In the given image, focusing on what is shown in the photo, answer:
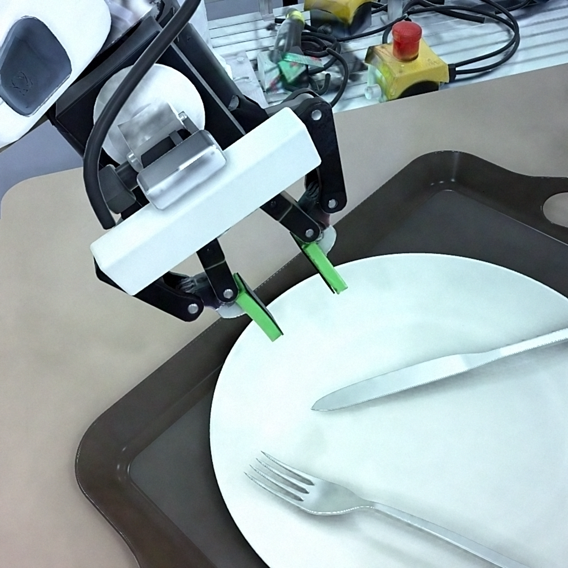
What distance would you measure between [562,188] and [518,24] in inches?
25.05

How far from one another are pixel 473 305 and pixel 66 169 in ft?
6.278

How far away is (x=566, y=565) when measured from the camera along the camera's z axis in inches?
13.83

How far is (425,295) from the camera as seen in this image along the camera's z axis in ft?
1.598

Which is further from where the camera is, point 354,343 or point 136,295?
point 354,343

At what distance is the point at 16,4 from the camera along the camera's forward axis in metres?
0.229

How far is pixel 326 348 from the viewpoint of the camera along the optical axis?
0.467 meters

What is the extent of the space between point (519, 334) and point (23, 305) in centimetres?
35.9

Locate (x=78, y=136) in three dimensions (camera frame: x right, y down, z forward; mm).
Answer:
(-78, -56, 265)

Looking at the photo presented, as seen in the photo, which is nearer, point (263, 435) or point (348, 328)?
point (263, 435)

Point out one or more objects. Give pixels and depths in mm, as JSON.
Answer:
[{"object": "silver fork", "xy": [337, 495], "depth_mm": 385}]

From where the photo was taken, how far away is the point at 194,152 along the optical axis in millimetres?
220

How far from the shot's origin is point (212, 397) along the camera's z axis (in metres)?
0.454

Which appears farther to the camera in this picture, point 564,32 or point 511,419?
point 564,32

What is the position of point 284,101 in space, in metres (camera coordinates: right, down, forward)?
(0.000, -0.090, 0.345)

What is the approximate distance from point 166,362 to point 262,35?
30.80 inches

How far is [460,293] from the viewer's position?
1.587 feet

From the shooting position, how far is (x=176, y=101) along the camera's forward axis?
0.832ft
